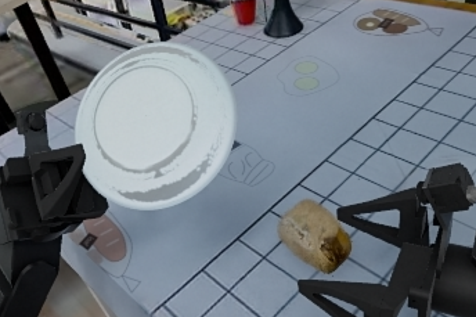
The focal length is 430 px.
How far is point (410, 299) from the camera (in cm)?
31.4
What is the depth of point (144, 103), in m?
0.367
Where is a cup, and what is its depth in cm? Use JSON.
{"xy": [248, 14], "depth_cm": 107.9}
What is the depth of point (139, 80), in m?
0.372
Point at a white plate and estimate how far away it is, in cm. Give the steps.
Location: (125, 125)
Edge pixels: (94, 187), (217, 64)
Size in the image = √((217 - 94)² + (187 - 64)²) = 174 px
Actual size ≈ 15.4 cm
Distance from the camera = focal length × actual size / size in the image = 430 × 15.4 / 174 = 38.1 cm
